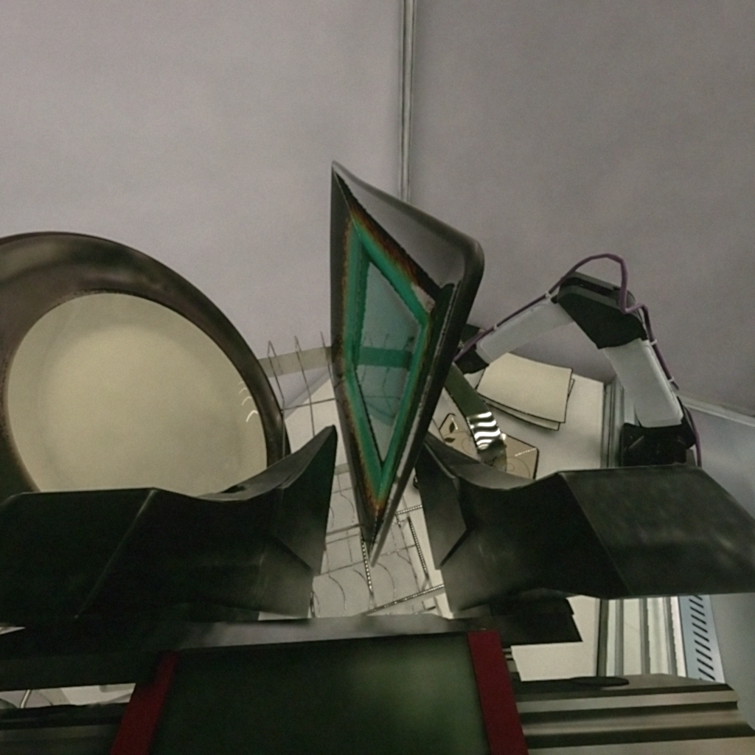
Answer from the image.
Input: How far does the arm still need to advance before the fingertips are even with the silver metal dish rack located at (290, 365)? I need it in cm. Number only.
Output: 16
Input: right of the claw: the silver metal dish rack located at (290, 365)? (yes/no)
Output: No
